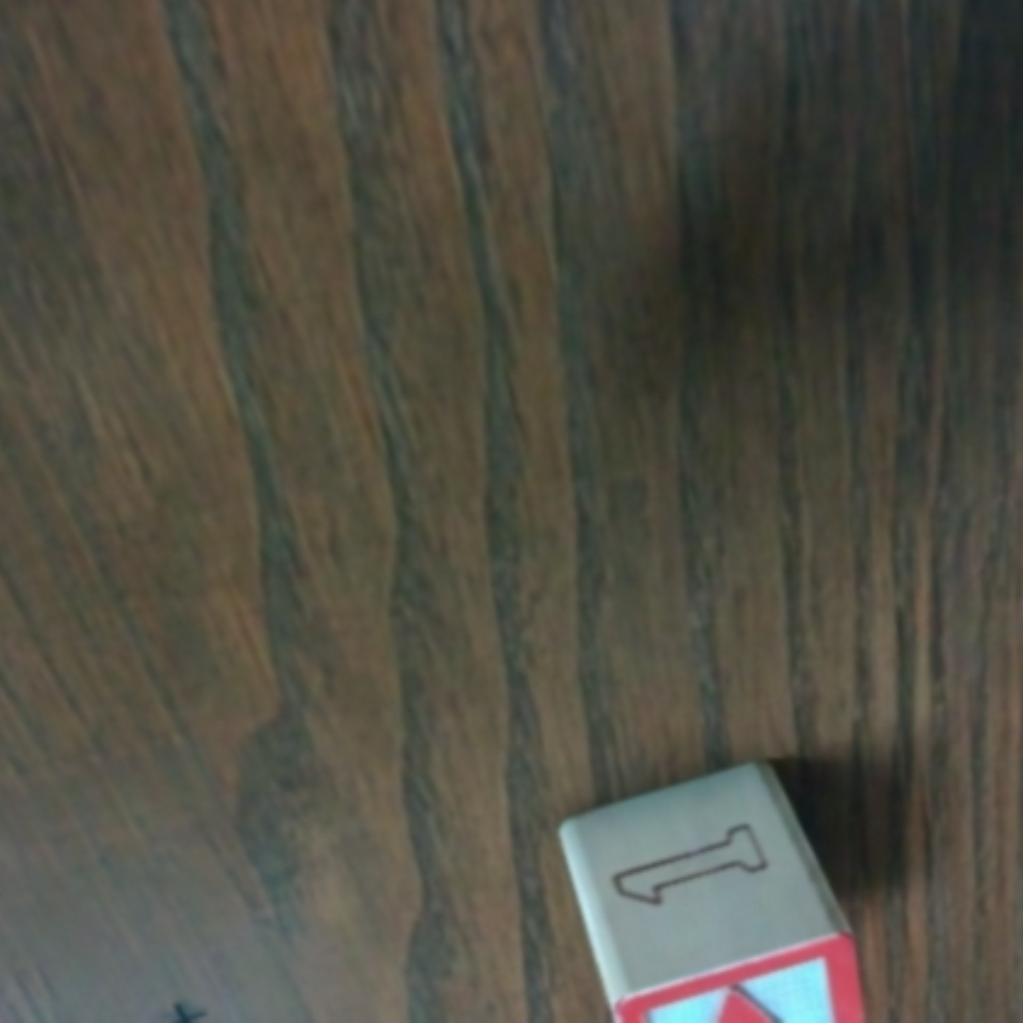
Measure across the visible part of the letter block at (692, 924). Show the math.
True size ≈ 3.0 cm
Endpoints: (593, 953), (828, 886)
Apparent size = √((828 − 593)² + (953 − 886)²) = 244 px
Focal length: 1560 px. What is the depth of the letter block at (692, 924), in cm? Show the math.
Depth = focal length × true size / apparent size = 1560 × 3.0 / 244 = 19.2 cm
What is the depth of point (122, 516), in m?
0.171
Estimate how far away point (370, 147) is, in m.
0.151
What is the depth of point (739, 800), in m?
0.204
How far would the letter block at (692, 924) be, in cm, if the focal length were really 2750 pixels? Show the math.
Depth = focal length × true size / apparent size = 2750 × 3.0 / 244 = 33.8 cm
